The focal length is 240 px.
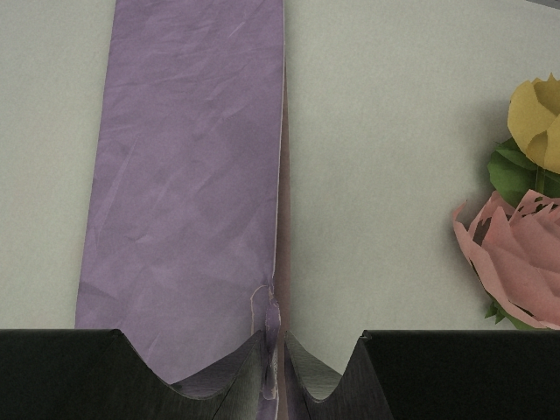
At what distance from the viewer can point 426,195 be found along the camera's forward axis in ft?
0.517

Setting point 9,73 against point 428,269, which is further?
point 9,73

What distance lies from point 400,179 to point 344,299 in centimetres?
8.6

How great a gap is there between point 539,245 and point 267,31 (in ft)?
0.650

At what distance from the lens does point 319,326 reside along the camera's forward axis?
0.472 feet

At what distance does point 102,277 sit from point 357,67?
0.717ft

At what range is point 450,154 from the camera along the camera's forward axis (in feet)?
0.534

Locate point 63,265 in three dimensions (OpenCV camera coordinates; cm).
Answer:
(-13.6, 3.5, 15.4)

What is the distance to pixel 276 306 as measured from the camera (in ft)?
0.408

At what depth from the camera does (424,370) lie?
0.015 meters

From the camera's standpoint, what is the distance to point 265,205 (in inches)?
5.48

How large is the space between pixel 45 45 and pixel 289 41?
0.185m

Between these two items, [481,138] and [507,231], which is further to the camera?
[481,138]

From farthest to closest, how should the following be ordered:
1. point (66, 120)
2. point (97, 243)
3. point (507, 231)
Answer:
1. point (66, 120)
2. point (97, 243)
3. point (507, 231)

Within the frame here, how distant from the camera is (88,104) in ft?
0.574

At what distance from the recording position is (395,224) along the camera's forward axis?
15.5cm

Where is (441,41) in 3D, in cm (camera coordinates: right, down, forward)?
(12.0, -12.5, 17.9)
